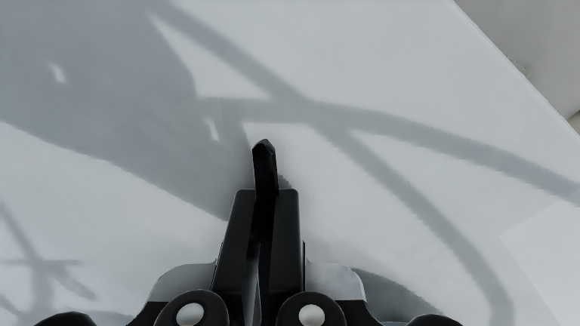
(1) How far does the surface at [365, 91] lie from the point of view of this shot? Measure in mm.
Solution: approximately 75 mm
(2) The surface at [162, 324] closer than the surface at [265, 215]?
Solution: yep
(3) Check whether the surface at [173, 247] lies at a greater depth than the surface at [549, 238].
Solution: yep
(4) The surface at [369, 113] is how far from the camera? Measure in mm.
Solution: approximately 78 mm
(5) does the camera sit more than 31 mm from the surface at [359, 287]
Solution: yep
